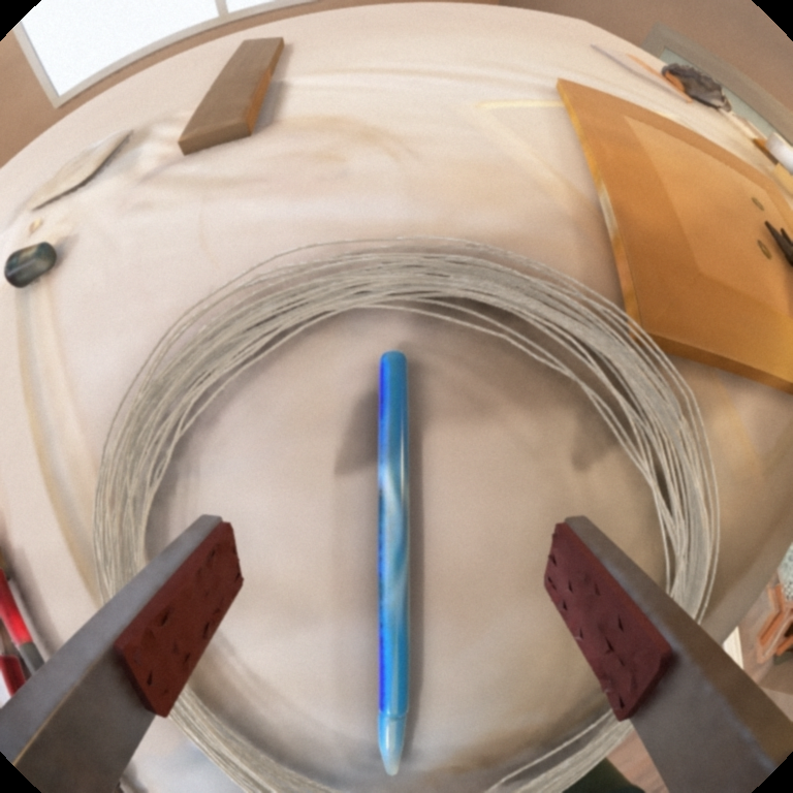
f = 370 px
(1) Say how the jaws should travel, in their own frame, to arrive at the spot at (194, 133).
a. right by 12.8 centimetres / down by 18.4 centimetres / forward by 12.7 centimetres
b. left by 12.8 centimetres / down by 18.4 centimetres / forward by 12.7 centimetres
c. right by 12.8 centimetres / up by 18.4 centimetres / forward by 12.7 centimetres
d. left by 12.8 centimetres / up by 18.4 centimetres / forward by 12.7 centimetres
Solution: d.
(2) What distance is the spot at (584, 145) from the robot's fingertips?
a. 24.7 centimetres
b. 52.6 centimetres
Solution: a.
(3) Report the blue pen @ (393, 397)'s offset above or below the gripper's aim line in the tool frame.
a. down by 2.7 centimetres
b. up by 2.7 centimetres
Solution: b.
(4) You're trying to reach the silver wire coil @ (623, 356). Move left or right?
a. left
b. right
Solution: b.
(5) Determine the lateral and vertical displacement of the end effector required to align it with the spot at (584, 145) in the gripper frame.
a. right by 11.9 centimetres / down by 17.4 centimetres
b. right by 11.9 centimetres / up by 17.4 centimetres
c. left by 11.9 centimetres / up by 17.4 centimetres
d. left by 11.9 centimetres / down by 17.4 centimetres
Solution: b.
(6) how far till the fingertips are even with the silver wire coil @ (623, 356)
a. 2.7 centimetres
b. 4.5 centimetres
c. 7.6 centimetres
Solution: b.
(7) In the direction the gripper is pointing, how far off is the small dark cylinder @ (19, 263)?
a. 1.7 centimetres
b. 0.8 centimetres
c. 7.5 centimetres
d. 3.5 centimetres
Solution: c.
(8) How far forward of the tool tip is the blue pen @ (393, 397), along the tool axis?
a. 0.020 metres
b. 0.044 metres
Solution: b.
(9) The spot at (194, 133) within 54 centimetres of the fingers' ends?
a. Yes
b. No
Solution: a.
